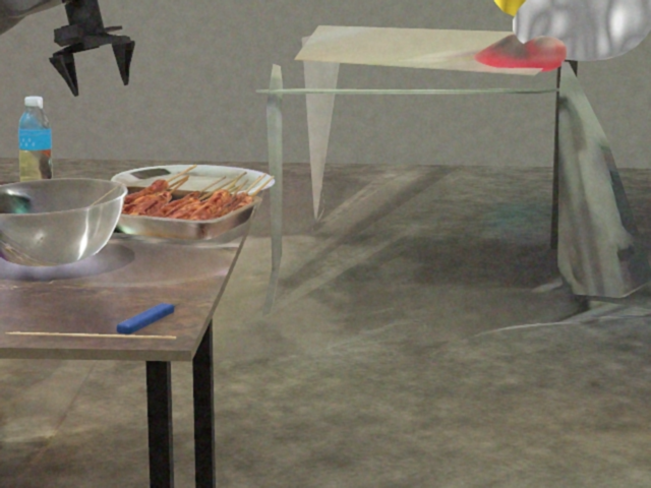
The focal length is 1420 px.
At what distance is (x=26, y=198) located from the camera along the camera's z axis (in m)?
2.232

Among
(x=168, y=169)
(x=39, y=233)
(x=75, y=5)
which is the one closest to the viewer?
(x=39, y=233)

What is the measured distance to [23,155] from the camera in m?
2.545

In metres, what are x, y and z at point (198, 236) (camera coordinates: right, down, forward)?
(-0.201, -0.012, 2.247)

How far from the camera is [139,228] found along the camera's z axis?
7.473 ft

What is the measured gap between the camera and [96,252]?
2127 mm

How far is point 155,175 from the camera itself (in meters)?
2.723

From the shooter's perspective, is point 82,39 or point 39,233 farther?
point 82,39

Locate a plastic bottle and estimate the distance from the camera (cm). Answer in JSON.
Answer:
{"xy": [39, 124], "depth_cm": 253.2}

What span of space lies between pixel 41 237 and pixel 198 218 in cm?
33.2

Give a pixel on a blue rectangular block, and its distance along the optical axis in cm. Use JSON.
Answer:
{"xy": [128, 329], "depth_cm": 177.9}

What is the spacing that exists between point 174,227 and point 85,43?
1.263 ft

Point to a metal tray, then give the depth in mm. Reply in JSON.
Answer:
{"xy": [184, 232], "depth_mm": 2250}

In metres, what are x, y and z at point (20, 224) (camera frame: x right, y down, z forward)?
(-0.435, -0.028, 2.023)

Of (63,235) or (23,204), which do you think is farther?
(23,204)

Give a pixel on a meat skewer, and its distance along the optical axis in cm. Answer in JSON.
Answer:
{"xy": [169, 206], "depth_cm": 237.3}

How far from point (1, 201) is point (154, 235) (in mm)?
245

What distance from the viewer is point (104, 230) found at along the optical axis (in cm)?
209.2

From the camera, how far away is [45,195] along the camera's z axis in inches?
88.27

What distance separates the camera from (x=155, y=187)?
2432 millimetres

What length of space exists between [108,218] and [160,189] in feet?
1.186
